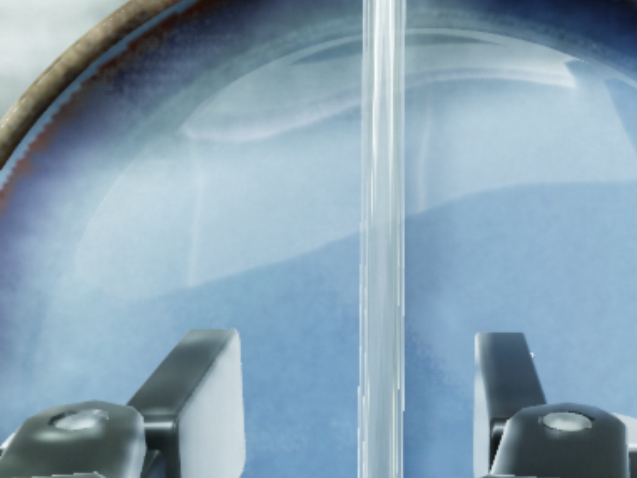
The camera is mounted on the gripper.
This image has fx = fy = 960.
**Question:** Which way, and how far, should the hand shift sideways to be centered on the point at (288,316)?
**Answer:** left 2 centimetres

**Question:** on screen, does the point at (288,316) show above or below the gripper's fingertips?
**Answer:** above

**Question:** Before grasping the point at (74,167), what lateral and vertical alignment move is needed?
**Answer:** left 7 centimetres, then up 2 centimetres

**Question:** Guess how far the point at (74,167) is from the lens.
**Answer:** 22 centimetres

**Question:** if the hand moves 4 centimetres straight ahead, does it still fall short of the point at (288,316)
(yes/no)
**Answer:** yes

